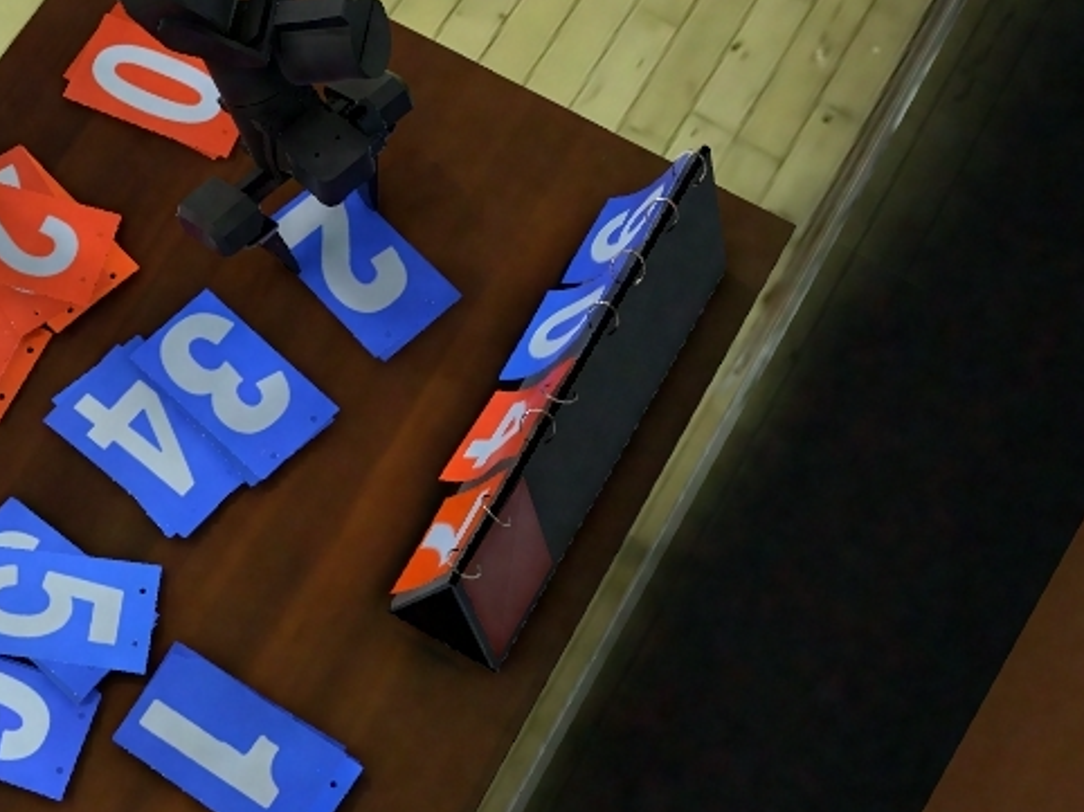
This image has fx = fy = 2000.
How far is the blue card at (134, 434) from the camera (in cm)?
151.1
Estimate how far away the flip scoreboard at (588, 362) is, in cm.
138.5
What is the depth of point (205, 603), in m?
1.405
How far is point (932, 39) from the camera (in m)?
2.446
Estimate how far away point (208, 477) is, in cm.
143.5
